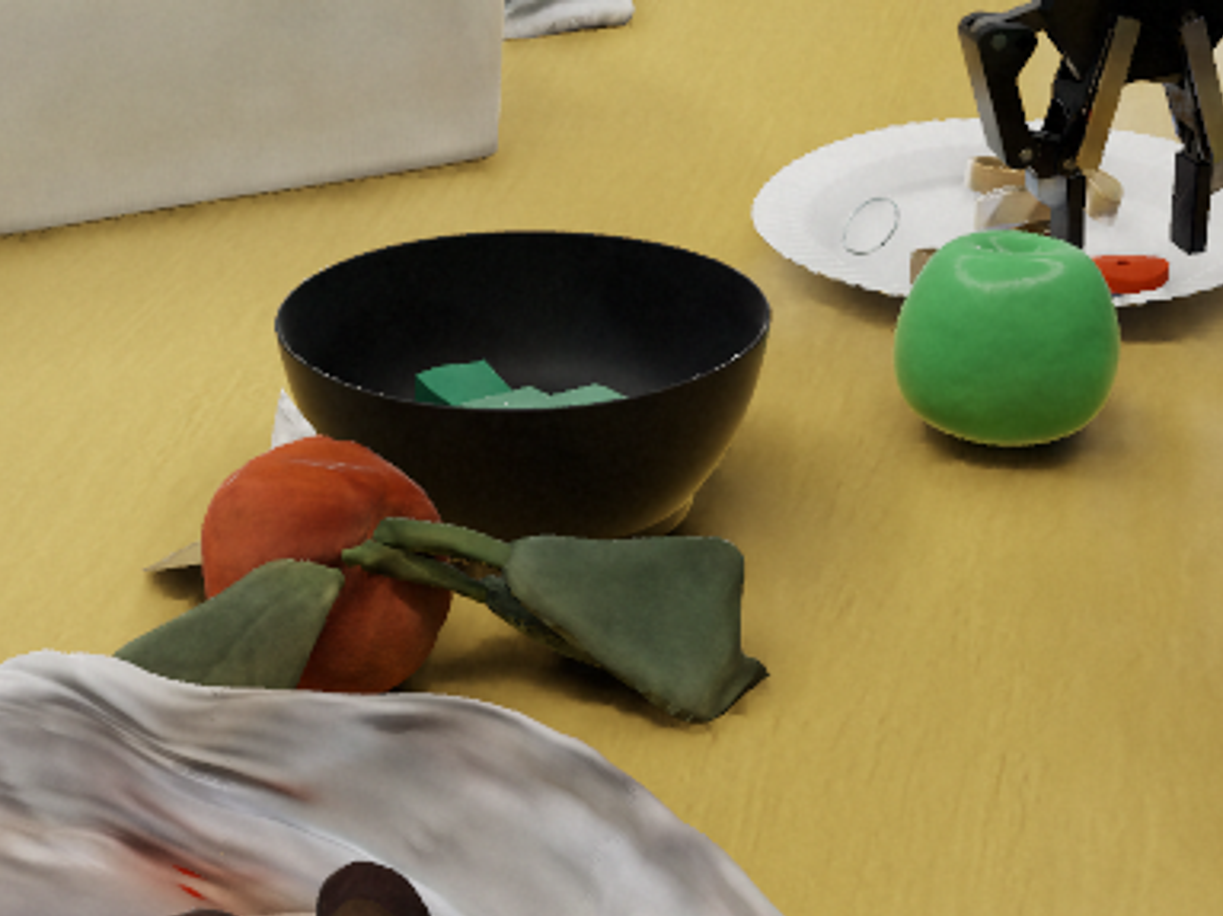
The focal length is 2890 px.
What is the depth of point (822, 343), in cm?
113.6
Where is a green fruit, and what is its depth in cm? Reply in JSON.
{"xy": [1010, 330], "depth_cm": 100.0}
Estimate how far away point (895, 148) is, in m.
1.29
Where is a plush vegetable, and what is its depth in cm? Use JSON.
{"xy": [295, 614], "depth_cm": 85.6}
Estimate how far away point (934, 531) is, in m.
0.98
